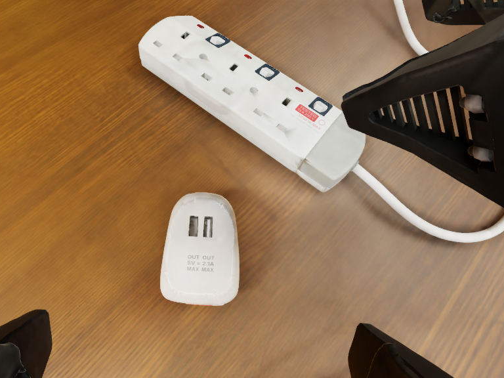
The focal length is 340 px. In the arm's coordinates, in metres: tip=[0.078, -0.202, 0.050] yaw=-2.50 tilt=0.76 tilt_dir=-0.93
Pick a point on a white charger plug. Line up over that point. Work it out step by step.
White charger plug: pixel (210, 228)
Spot straight below the gripper: (198, 331)
Error right in the image ≈ 0.003 m
Error up in the image ≈ 0.060 m
Image right, in the arm's axes = (cos(yaw), sin(yaw)) = (cos(-2.50), sin(-2.50)) = (-0.801, -0.598)
Image up, in the arm's axes = (-sin(yaw), cos(yaw)) = (0.598, -0.801)
Move = error right · image right + error up · image up = 0.003 · (-0.801, -0.598) + 0.060 · (0.598, -0.801) = (0.033, -0.050) m
New position = tip + move = (0.078, -0.202) + (0.033, -0.050) = (0.111, -0.252) m
Length of the move = √(0.033² + (-0.050)²) = 0.060 m
Lined up before moving (within 0.02 m)? 0.060 ≥ 0.02, so no
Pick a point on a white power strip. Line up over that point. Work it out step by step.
White power strip: pixel (191, 63)
Spot straight below the gripper: (198, 331)
Error right in the image ≈ -0.022 m
Error up in the image ≈ 0.206 m
Image right, in the arm's axes = (cos(yaw), sin(yaw)) = (cos(-2.50), sin(-2.50)) = (-0.801, -0.598)
Image up, in the arm's axes = (-sin(yaw), cos(yaw)) = (0.598, -0.801)
Move = error right · image right + error up · image up = -0.022 · (-0.801, -0.598) + 0.206 · (0.598, -0.801) = (0.141, -0.152) m
New position = tip + move = (0.078, -0.202) + (0.141, -0.152) = (0.219, -0.354) m
Length of the move = √(0.141² + (-0.152)²) = 0.207 m
Lined up before moving (within 0.02 m)? 0.207 ≥ 0.02, so no
